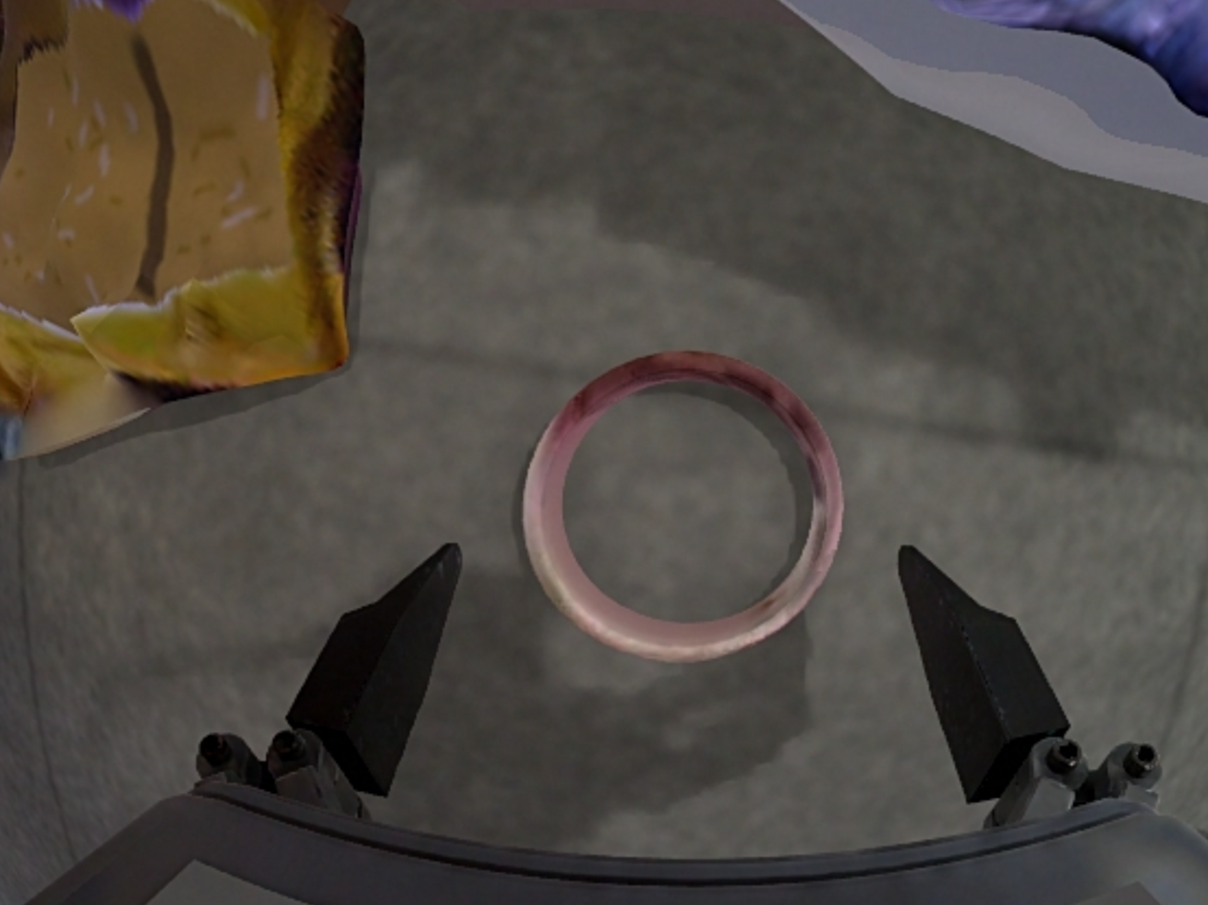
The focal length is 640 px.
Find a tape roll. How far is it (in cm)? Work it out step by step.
Location: (550, 454)
Opposite edges: (523, 507), (843, 507)
Apparent size = 843 − 523 = 320 px
True size ≈ 8.1 cm
Distance from the camera = focal length × true size / apparent size = 640 × 8.1 / 320 = 16.2 cm
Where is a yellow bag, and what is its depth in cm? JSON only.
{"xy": [230, 175], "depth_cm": 13.7}
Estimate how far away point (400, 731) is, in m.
0.10
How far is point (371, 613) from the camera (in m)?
0.10
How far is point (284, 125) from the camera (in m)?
0.13
